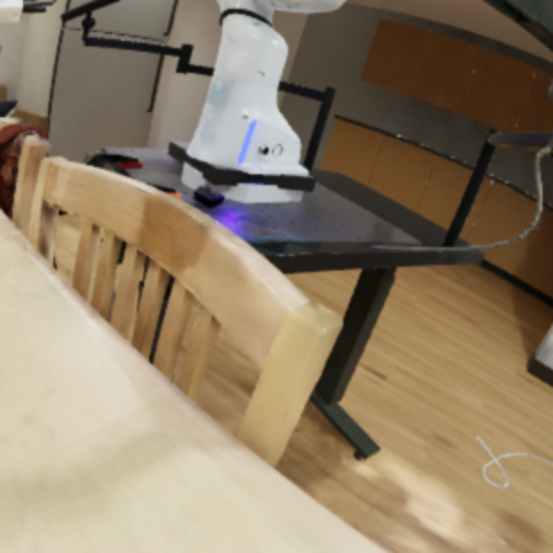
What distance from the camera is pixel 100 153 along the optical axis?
0.653 meters

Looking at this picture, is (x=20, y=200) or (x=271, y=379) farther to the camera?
(x=20, y=200)

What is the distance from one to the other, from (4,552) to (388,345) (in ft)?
6.234

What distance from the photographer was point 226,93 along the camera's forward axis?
59.4cm

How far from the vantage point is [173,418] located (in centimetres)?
28.3

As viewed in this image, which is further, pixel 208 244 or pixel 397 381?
pixel 397 381

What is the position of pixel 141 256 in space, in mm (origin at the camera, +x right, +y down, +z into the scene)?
(-148, -24, 426)

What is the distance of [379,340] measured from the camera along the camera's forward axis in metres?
1.929

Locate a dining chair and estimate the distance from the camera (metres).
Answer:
(303, 345), 0.259 metres

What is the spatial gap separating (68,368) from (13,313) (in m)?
0.105

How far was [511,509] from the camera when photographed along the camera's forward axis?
43.13 inches

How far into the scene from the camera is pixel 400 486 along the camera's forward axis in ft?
3.707

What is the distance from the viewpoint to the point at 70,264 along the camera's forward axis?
73.53 inches

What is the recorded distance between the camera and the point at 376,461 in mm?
1211

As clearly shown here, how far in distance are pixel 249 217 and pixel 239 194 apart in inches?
2.99

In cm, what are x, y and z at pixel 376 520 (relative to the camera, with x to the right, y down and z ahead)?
(28.9, 70.4, 99.5)

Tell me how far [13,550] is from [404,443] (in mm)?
1389

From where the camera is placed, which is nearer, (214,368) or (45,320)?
(45,320)
